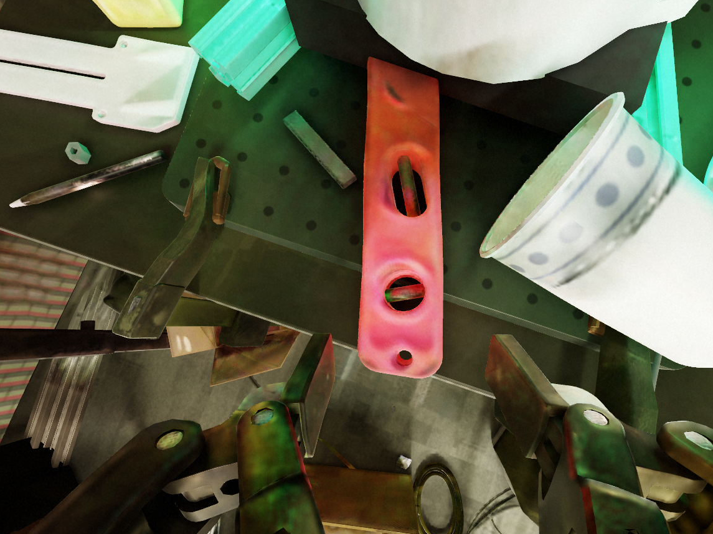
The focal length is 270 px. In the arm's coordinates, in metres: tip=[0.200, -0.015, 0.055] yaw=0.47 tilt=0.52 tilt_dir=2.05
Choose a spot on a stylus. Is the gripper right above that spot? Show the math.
Stylus: at (65, 188)
Spot straight below the gripper: (407, 344)
Gap right in the picture: about -0.200 m
Gap up in the picture: about 0.089 m
Picture right, in the arm's axes = (cos(yaw), sin(yaw)) = (cos(0.47), sin(0.47)) = (0.892, 0.453)
Picture up, in the arm's axes = (-sin(yaw), cos(yaw)) = (-0.453, 0.892)
Move = gap right * picture right + gap up * picture up = -0.200 * (0.892, 0.453) + 0.089 * (-0.453, 0.892) = (-0.219, -0.011) m
Goal = tip + move = (0.200, -0.015) + (-0.219, -0.011) = (-0.019, -0.026) m
Length of the move = sqrt((-0.219)^2 + (-0.011)^2) = 0.219 m
Lined up (within 0.02 m)? 0.219 >= 0.02, so no
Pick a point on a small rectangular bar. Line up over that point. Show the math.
Small rectangular bar: at (319, 146)
Spot straight below the gripper: (407, 344)
Gap right in the picture: about -0.048 m
Gap up in the picture: about 0.109 m
Picture right, in the arm's axes = (cos(yaw), sin(yaw)) = (cos(0.47), sin(0.47)) = (0.892, 0.453)
Picture up, in the arm's axes = (-sin(yaw), cos(yaw)) = (-0.453, 0.892)
Move = gap right * picture right + gap up * picture up = -0.048 * (0.892, 0.453) + 0.109 * (-0.453, 0.892) = (-0.092, 0.075) m
Goal = tip + move = (0.200, -0.015) + (-0.092, 0.075) = (0.108, 0.060) m
Length of the move = sqrt((-0.092)^2 + 0.075^2) = 0.119 m
Lined up already (within 0.02 m)? 0.119 >= 0.02, so no
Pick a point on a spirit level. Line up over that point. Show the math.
Spirit level: at (416, 135)
Spot straight below the gripper: (407, 344)
Gap right in the picture: about 0.005 m
Gap up in the picture: about 0.105 m
Picture right, in the arm's axes = (cos(yaw), sin(yaw)) = (cos(0.47), sin(0.47)) = (0.892, 0.453)
Picture up, in the arm's axes = (-sin(yaw), cos(yaw)) = (-0.453, 0.892)
Move = gap right * picture right + gap up * picture up = 0.005 * (0.892, 0.453) + 0.105 * (-0.453, 0.892) = (-0.043, 0.096) m
Goal = tip + move = (0.200, -0.015) + (-0.043, 0.096) = (0.157, 0.081) m
Length of the move = sqrt((-0.043)^2 + 0.096^2) = 0.105 m
Lined up already (within 0.02 m)? 0.105 >= 0.02, so no
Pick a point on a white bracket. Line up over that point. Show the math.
White bracket: at (158, 77)
Spot straight below the gripper: (407, 344)
Gap right in the picture: about -0.152 m
Gap up in the picture: about 0.164 m
Picture right, in the arm's axes = (cos(yaw), sin(yaw)) = (cos(0.47), sin(0.47)) = (0.892, 0.453)
Picture up, in the arm's axes = (-sin(yaw), cos(yaw)) = (-0.453, 0.892)
Move = gap right * picture right + gap up * picture up = -0.152 * (0.892, 0.453) + 0.164 * (-0.453, 0.892) = (-0.210, 0.077) m
Goal = tip + move = (0.200, -0.015) + (-0.210, 0.077) = (-0.010, 0.062) m
Length of the move = sqrt((-0.210)^2 + 0.077^2) = 0.224 m
Lined up already (within 0.02 m)? 0.224 >= 0.02, so no
